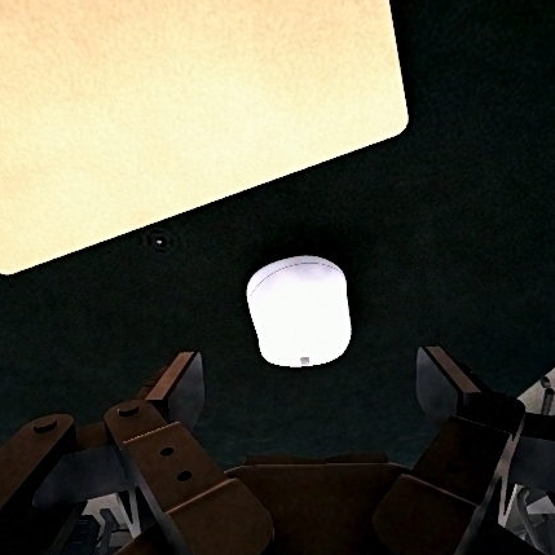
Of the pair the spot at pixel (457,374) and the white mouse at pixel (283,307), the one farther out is the white mouse at pixel (283,307).
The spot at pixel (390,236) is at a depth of 20.9 centimetres.
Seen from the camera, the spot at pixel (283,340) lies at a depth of 22.4 centimetres.
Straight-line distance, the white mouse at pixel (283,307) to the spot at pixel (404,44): 12.7 centimetres.
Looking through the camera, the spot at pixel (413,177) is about 18.3 centimetres away.
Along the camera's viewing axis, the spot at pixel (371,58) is 13.8 centimetres out.
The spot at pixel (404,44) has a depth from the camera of 14.2 centimetres.
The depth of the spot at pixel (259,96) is 14.8 centimetres.
